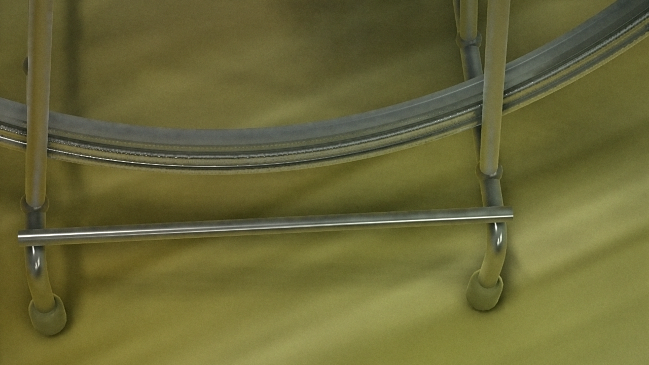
The depth of the silver wire lid rack at (33, 202) is 0.307 m.
From the lens, the spot at pixel (92, 231) is about 0.304 m away.
Seen from the camera, the spot at pixel (336, 357) lies at a depth of 0.328 m.
In this image, the depth of the spot at pixel (425, 145) is roughly 0.360 m.
Looking through the camera, the spot at pixel (519, 146) is about 0.362 m away.
distance from the silver wire lid rack at (33, 202) to the spot at pixel (519, 146) is roughly 0.133 m
The real-world distance between the spot at pixel (349, 194) and the spot at pixel (425, 145) is approximately 0.026 m.
